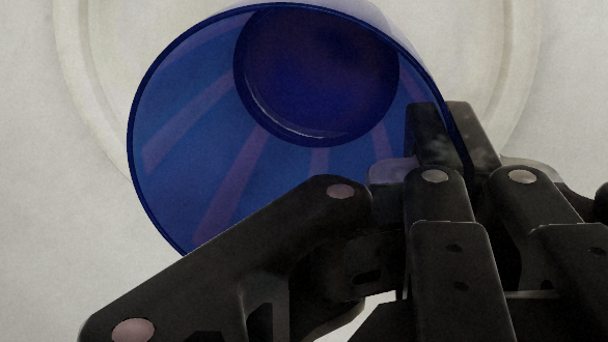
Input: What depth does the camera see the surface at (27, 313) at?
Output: Roughly 14 in from the viewpoint.
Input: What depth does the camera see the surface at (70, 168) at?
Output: Roughly 12 in from the viewpoint.
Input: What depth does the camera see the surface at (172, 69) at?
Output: Roughly 7 in from the viewpoint.
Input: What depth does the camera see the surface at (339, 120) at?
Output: Roughly 9 in from the viewpoint.
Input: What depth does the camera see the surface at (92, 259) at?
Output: Roughly 13 in from the viewpoint.
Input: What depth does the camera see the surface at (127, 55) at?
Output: Roughly 10 in from the viewpoint.
